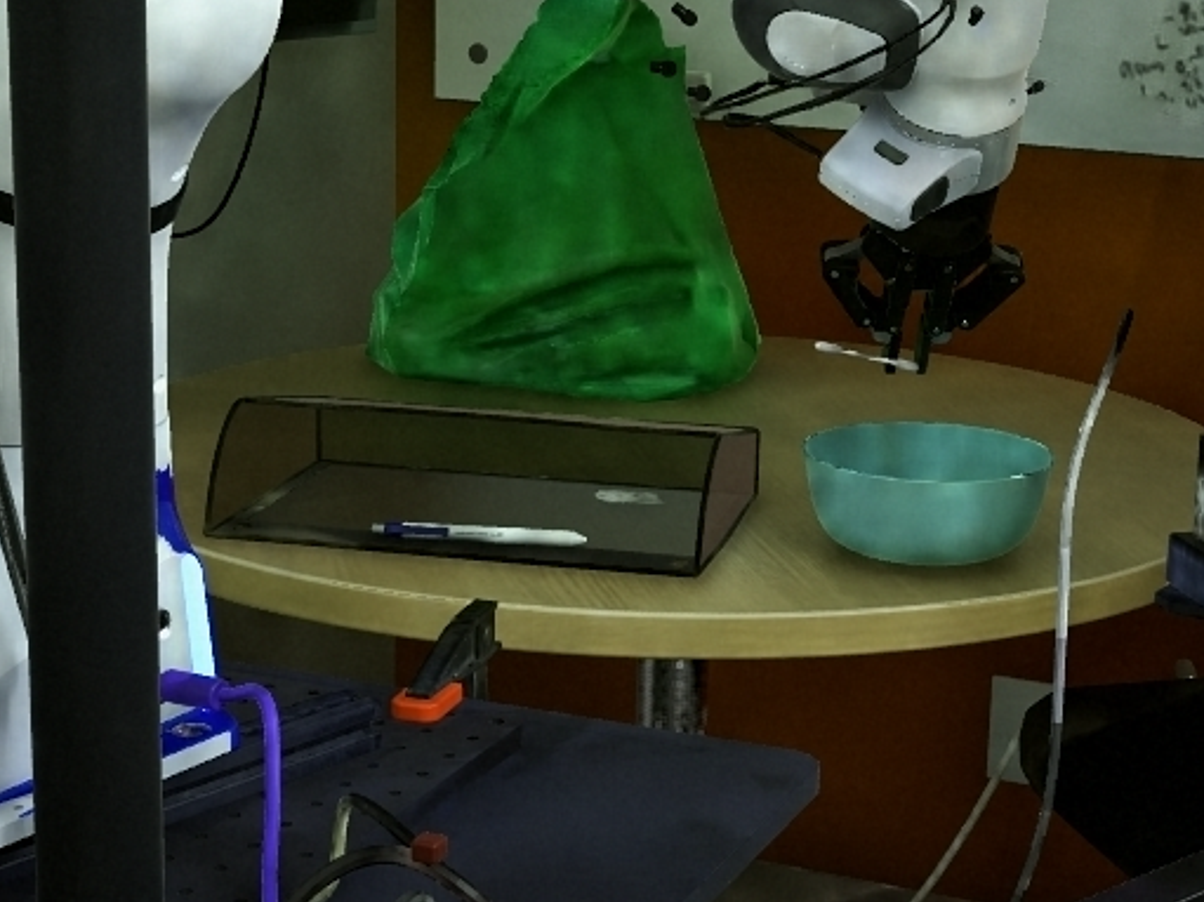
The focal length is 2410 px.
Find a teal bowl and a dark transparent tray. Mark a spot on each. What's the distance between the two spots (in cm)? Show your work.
Teal bowl: at (917, 483), depth ≈ 153.6 cm
Dark transparent tray: at (302, 491), depth ≈ 170.0 cm
Difference in the image plane ≈ 43.0 cm
Depth difference = 170.0 - 153.6 = 16.4 cm
Distance = √(difference in the image plane² + depth difference²) = √(43.0² + 16.4²) = 46.0 cm
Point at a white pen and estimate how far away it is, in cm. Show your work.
Position in the image: (418, 533)
Edges: (372, 528), (586, 539)
Size in the image = √((586 - 372)² + (539 - 528)²) = 214 px
True size ≈ 14.2 cm
Depth = focal length × true size / size in the image = 2410 × 14.2 / 214 = 159.9 cm
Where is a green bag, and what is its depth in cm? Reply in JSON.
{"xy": [557, 217], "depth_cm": 195.7}
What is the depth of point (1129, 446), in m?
1.96
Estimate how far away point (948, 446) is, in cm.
169.6
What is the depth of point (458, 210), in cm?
187.6
